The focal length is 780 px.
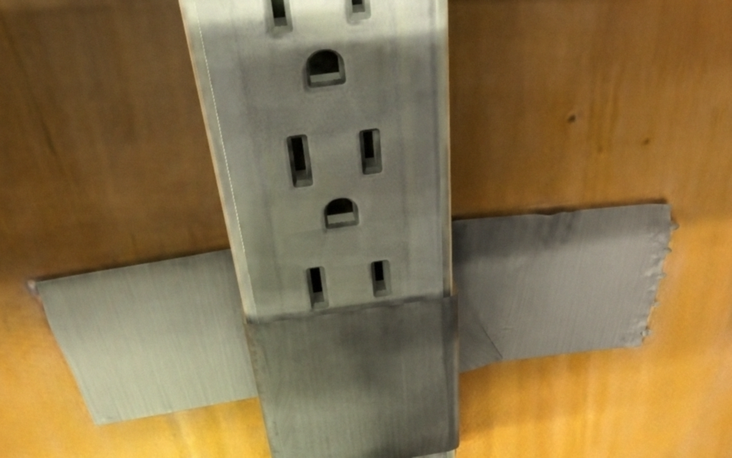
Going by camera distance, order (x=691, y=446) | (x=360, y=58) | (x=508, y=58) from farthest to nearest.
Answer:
1. (x=691, y=446)
2. (x=508, y=58)
3. (x=360, y=58)

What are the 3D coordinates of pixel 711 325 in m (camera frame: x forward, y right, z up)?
(0.217, 0.096, -0.027)

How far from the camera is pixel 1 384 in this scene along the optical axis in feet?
0.621

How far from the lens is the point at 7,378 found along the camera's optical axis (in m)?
0.189

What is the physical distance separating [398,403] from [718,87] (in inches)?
3.96

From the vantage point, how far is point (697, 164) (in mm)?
186

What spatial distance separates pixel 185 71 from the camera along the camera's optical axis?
154mm

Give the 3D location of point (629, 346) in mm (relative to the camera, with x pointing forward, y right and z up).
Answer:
(214, 72, -32)

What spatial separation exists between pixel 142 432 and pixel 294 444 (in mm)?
54

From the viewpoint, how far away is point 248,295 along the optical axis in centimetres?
15.2

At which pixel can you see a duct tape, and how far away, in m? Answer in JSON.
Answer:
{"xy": [349, 388], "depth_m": 0.167}

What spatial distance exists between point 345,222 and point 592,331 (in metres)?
0.094

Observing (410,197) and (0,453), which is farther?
(0,453)

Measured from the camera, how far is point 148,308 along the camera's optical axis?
0.182 m

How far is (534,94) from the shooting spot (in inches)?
6.63

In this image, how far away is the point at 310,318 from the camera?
0.155 m

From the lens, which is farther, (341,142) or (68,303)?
(68,303)

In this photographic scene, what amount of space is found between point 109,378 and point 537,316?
109mm
